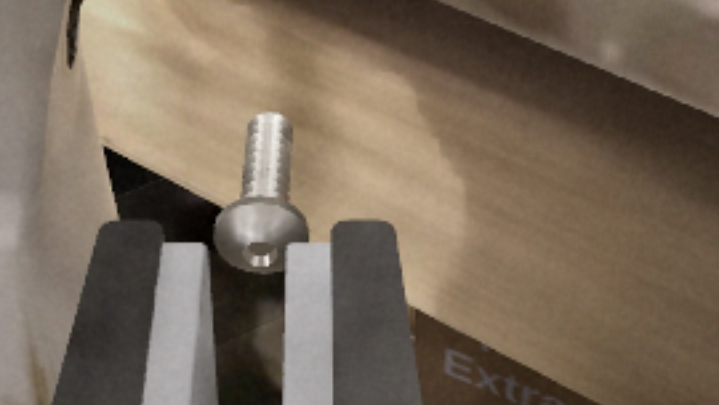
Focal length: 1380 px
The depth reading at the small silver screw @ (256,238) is 9.6 cm.
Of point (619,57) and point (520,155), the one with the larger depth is point (520,155).
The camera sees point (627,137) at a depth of 23.7 cm.
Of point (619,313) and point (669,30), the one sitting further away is point (619,313).
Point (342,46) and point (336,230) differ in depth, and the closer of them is point (336,230).
